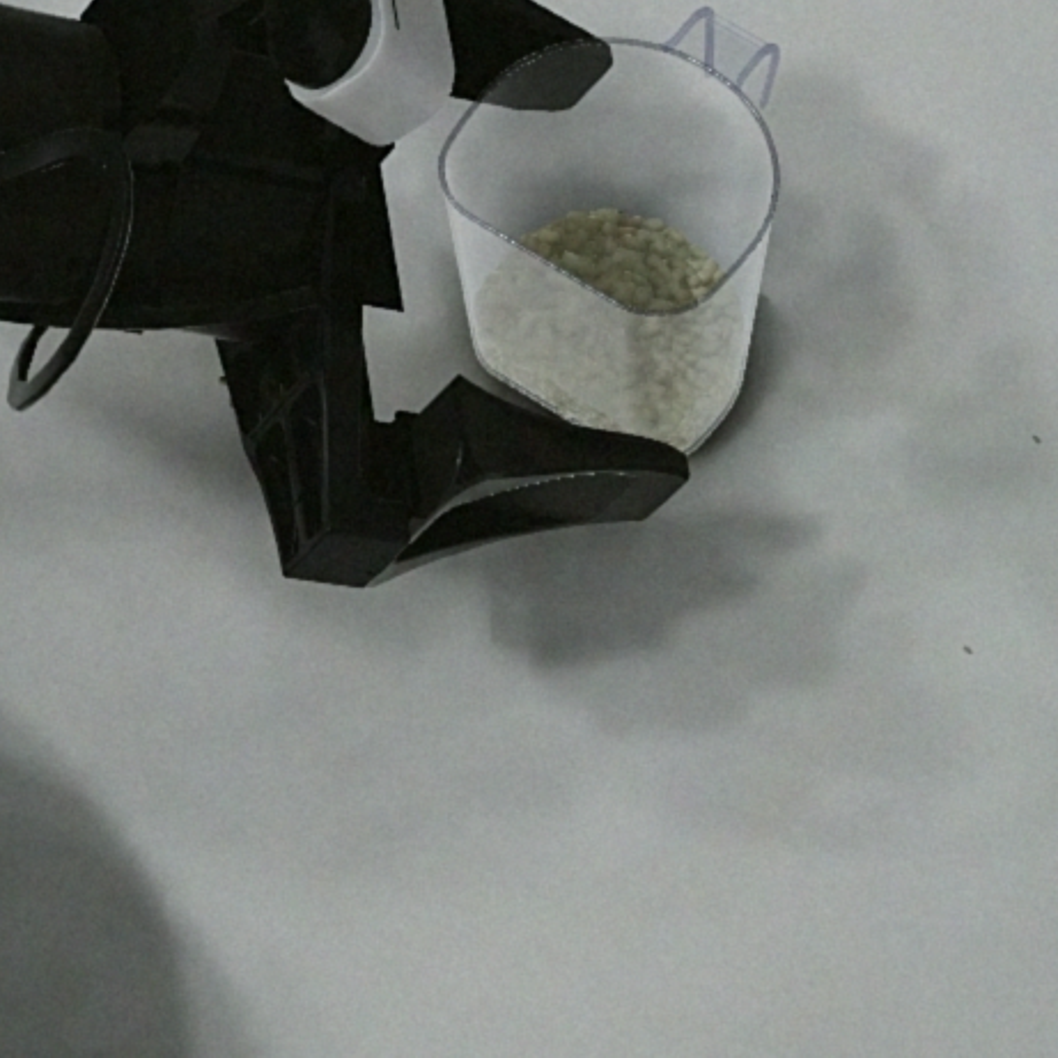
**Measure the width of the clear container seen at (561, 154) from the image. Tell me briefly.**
The clear container seen at (561, 154): about 2.9 inches.

